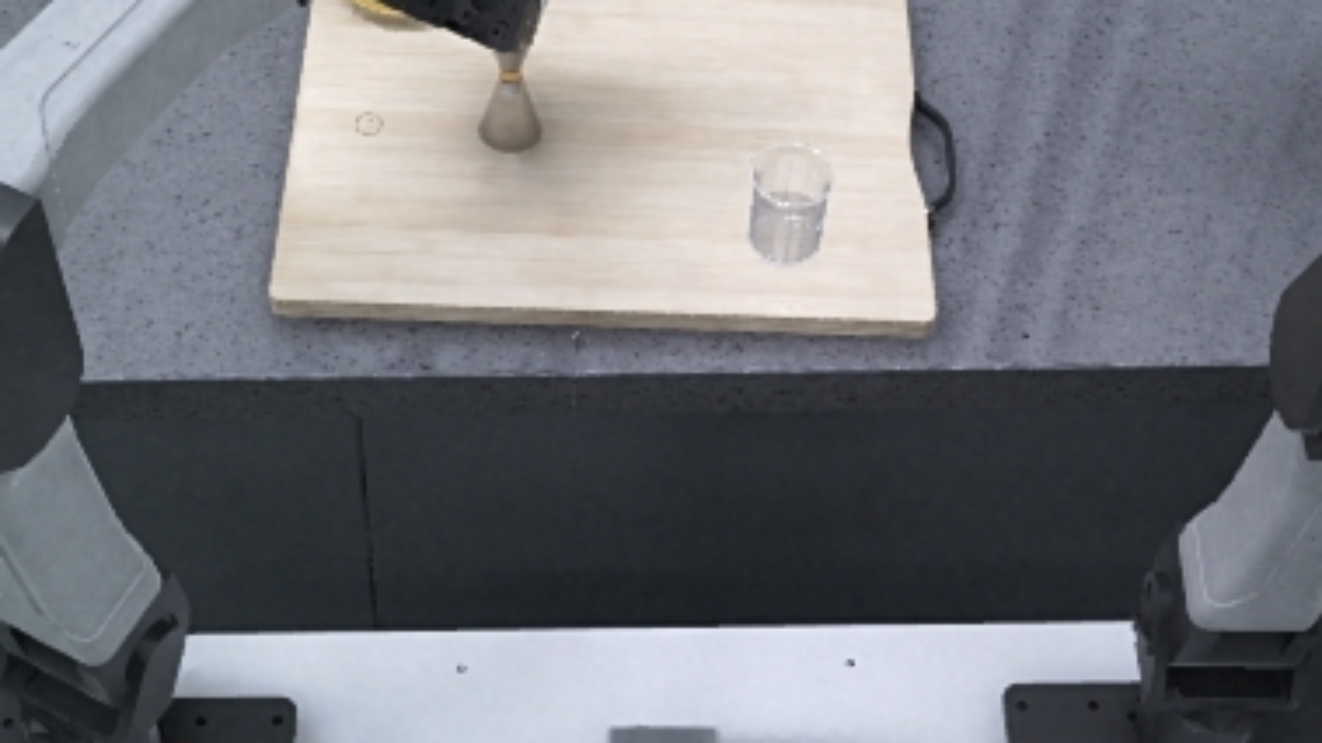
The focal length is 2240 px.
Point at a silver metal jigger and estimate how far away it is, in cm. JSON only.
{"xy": [514, 123], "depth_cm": 132.8}
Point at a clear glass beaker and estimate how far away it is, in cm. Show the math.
Location: (790, 197)
Endpoints: (791, 143), (791, 267)
Apparent span = 267 - 143 = 124 px
True span ≈ 7.2 cm
Depth = focal length * true span / apparent span = 2240 * 7.2 / 124 = 130.1 cm
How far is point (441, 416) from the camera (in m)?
1.325
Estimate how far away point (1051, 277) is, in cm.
133.7
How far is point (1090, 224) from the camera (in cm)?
136.6
